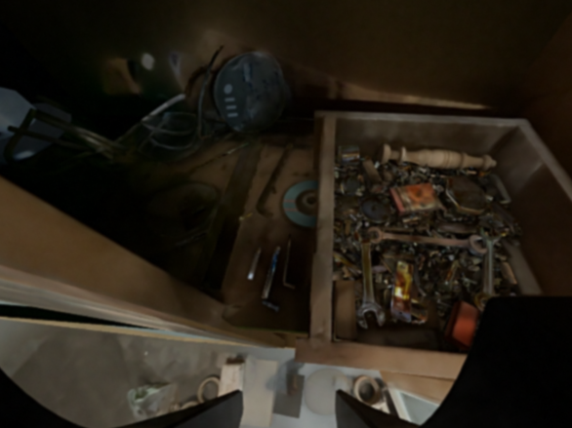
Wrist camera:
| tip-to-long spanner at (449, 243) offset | right: 19.4 cm; up: 1.2 cm; forward: 19.3 cm |
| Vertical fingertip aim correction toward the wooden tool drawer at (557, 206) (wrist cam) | up |
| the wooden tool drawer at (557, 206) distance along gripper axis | 17.3 cm |
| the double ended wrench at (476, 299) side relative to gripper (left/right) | right |
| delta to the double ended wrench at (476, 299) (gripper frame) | right: 20.4 cm; down: 4.2 cm; forward: 14.9 cm |
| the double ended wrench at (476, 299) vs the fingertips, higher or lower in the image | higher |
